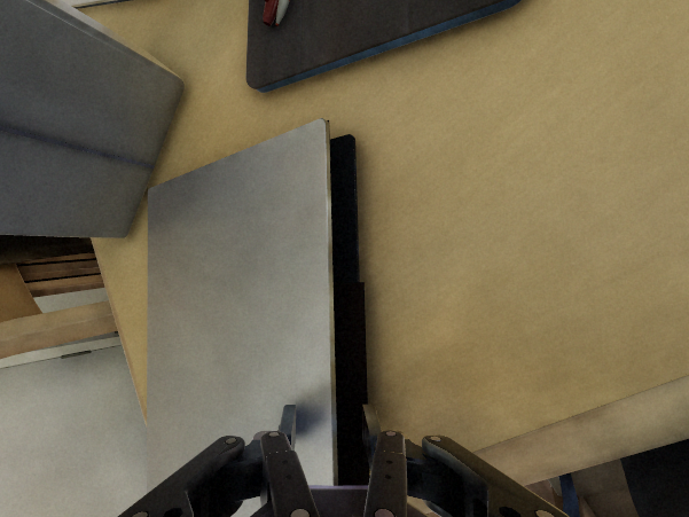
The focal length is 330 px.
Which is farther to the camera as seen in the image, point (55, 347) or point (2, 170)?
point (55, 347)

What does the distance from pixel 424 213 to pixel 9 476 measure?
1747mm

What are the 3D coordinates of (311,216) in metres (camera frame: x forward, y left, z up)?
(0.185, 0.020, 0.025)

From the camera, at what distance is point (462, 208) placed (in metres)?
0.19

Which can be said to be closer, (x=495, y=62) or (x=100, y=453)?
(x=495, y=62)

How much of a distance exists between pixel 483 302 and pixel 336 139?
0.13 metres

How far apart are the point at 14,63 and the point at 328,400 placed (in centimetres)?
31.4

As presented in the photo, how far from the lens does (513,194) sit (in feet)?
0.57

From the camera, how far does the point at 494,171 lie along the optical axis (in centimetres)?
17.9

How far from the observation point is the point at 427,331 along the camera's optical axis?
0.638 ft

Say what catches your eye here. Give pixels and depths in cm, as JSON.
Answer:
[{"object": "wooden chair", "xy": [10, 314], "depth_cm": 35.4}, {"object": "red pen", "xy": [271, 1], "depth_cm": 22.8}]

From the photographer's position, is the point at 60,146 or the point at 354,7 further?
the point at 60,146

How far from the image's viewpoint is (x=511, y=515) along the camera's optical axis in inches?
4.16

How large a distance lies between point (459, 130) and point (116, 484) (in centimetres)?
183.2

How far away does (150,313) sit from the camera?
0.30m

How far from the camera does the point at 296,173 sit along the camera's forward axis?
19.2cm

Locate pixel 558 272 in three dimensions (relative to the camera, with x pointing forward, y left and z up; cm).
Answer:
(16.5, -10.1, -0.6)

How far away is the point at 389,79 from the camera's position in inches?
8.18
